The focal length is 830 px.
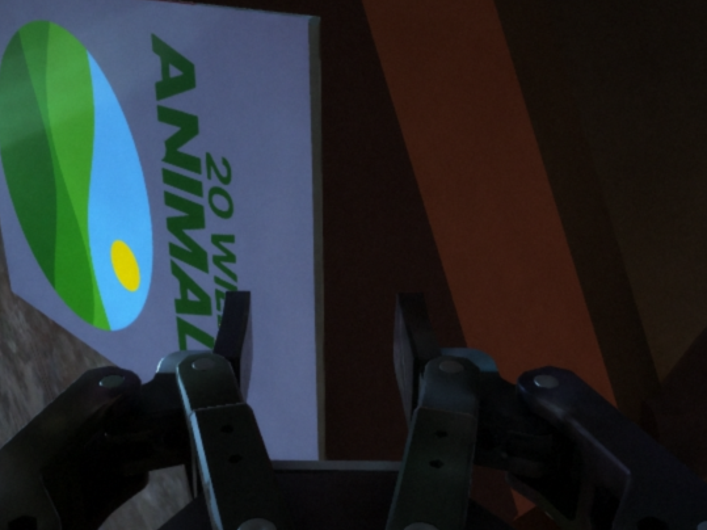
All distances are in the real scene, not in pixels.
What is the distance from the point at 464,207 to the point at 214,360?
0.259 m

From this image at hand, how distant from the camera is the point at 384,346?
0.371 meters

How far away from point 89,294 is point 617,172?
0.563 metres

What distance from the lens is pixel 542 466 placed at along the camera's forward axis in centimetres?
17.7

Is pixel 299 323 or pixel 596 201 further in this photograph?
pixel 596 201

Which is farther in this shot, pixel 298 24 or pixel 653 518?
pixel 298 24

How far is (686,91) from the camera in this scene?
0.714m

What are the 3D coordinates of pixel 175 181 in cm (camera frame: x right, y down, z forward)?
(-6.0, -2.8, 27.6)

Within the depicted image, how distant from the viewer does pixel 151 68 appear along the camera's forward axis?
26.9 centimetres

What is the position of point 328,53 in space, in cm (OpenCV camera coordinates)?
(-1.1, -9.5, 37.5)

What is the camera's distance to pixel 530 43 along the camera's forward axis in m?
0.470

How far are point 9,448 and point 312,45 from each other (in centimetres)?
12.3

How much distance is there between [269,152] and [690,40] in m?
0.572

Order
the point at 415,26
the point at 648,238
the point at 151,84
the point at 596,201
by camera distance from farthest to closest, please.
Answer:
the point at 648,238 > the point at 596,201 > the point at 415,26 > the point at 151,84

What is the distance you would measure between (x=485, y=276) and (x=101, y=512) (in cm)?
28.3

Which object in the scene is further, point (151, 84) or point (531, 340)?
point (531, 340)

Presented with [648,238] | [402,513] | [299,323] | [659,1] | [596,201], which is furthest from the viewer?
[648,238]

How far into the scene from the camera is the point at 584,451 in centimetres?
16.0

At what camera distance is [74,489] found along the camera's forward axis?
0.509 feet

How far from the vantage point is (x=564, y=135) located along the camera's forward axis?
47.7cm

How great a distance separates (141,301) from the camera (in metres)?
0.319

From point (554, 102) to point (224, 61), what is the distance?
281 mm

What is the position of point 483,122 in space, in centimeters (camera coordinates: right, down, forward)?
(6.7, -7.3, 43.6)
